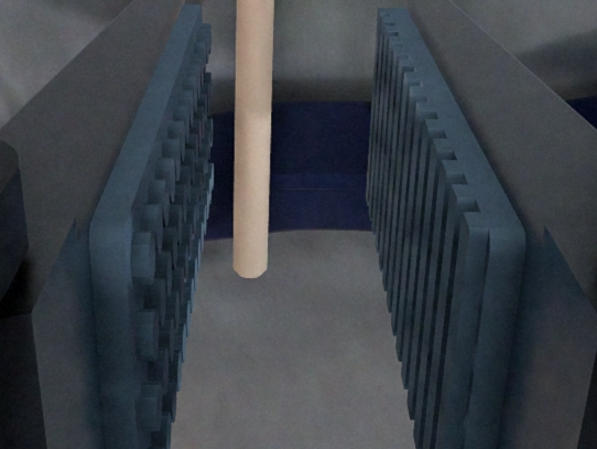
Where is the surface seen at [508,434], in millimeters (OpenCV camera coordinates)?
(12, 12, 56)

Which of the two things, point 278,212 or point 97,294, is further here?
point 278,212

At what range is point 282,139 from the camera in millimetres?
135

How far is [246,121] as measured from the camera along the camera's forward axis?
125 mm

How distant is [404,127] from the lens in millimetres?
83

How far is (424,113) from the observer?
7.4 cm

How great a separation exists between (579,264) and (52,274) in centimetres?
2.4

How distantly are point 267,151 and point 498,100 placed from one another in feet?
0.189

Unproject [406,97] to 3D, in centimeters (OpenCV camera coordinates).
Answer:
(0.9, -1.0, 8.2)

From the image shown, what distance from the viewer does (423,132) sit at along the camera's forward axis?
0.072 metres

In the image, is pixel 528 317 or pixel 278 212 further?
pixel 278 212

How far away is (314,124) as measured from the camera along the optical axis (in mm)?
136

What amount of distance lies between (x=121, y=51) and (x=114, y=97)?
0.53 inches

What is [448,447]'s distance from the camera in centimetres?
6.0

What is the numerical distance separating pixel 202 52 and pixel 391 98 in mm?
19

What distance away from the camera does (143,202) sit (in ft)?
0.200

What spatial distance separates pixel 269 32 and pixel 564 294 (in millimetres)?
83

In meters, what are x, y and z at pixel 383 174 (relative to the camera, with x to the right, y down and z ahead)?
(0.008, -0.005, 0.098)

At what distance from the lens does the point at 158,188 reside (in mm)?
63
